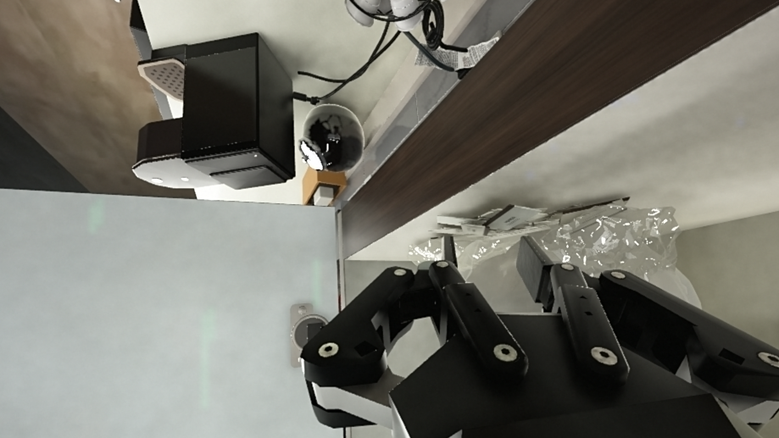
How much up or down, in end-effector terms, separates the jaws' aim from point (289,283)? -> 71 millimetres down
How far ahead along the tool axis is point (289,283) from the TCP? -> 70 millimetres
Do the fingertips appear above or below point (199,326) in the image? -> above
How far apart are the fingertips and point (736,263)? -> 293 millimetres
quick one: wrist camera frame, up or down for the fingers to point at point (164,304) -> down
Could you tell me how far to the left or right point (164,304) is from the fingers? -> 247 millimetres left
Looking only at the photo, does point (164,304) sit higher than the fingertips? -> no
